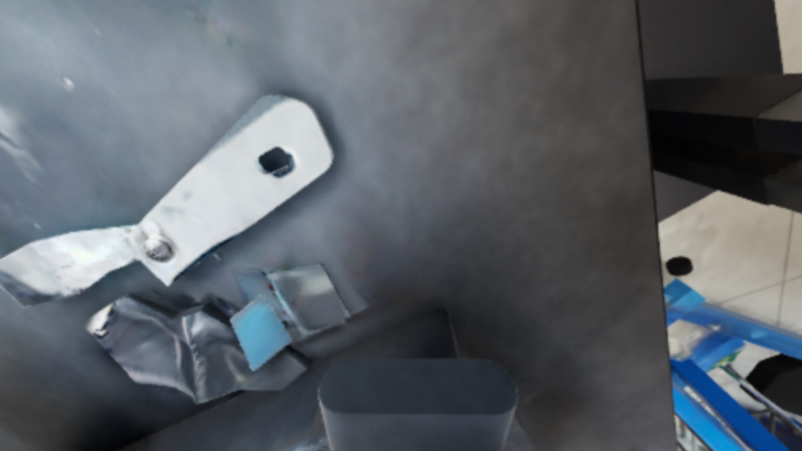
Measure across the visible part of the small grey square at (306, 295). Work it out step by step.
Real size ≈ 2.7 cm
Edge pixels: (287, 306), (332, 281)
Size in pixels = √((332 - 287)² + (306 - 281)²) = 51 px
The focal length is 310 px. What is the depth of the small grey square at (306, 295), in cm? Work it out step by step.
Depth = focal length · real size / size in pixels = 310 · 2.7 / 51 = 16.4 cm
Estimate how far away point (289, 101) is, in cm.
11.0
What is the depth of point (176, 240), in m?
0.135
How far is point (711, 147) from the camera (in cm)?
52.8
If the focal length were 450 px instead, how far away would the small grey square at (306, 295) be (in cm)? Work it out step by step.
Depth = focal length · real size / size in pixels = 450 · 2.7 / 51 = 23.8 cm
